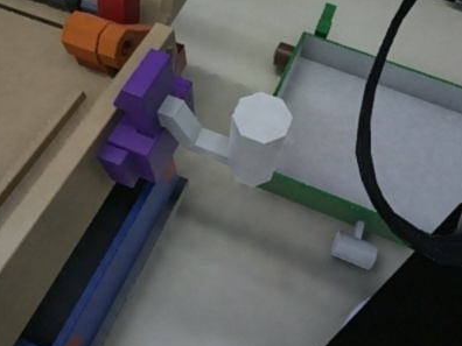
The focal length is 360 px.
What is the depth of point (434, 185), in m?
0.260
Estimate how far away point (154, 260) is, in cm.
22.0
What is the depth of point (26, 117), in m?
0.131
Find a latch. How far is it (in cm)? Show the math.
Location: (154, 118)
Endpoints: (114, 99), (276, 164)
Apparent size = √((276 − 114)² + (164 − 99)²) = 175 px
Real size ≈ 4.8 cm
Distance = focal length × real size / apparent size = 360 × 4.8 / 175 = 9.9 cm
